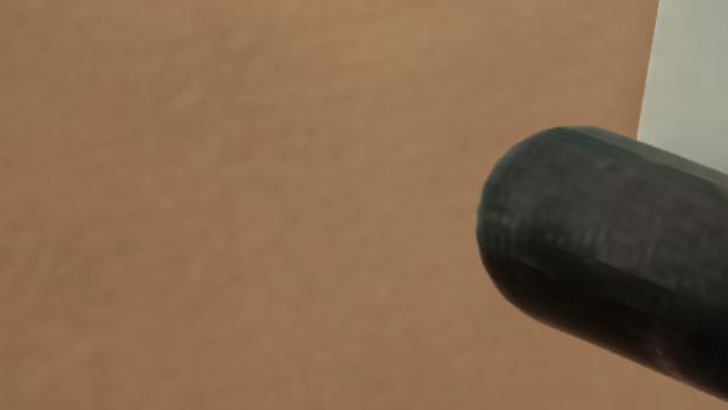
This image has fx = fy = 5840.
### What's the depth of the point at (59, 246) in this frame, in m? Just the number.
0.850

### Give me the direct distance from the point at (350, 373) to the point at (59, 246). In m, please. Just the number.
0.067

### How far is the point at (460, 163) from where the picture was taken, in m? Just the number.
0.816

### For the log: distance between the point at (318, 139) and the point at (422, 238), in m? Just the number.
0.032

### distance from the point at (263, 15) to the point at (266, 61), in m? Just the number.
0.010

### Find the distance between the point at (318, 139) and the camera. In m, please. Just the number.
0.835

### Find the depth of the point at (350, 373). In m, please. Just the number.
0.801

